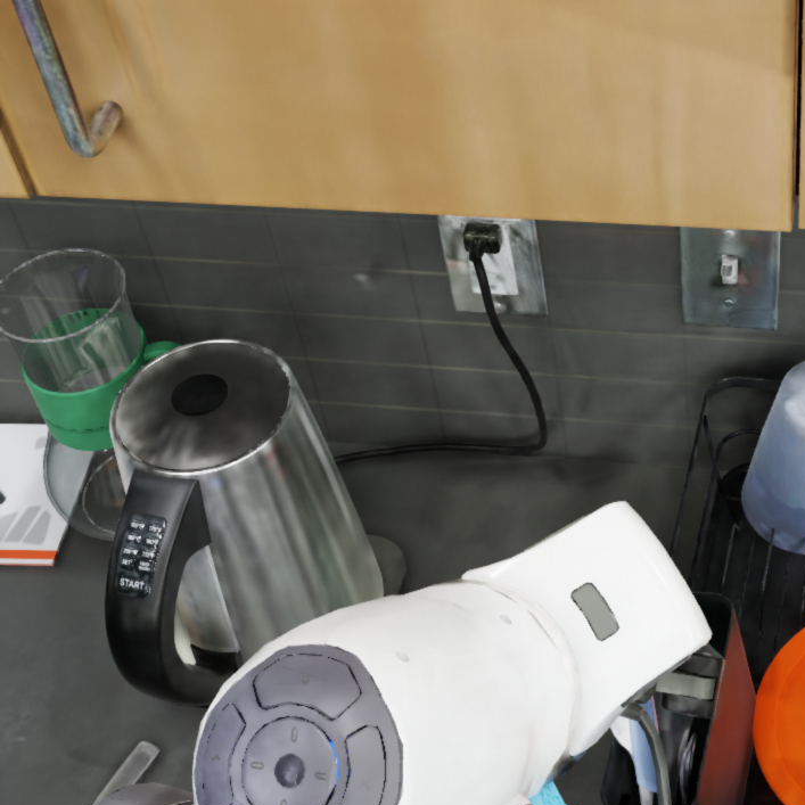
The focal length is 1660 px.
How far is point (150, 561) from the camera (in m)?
0.987
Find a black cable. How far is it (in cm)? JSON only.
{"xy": [493, 450], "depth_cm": 129.0}
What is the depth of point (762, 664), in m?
1.134
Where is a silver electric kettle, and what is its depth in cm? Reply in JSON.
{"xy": [224, 494], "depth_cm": 101.2}
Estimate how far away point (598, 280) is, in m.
1.149
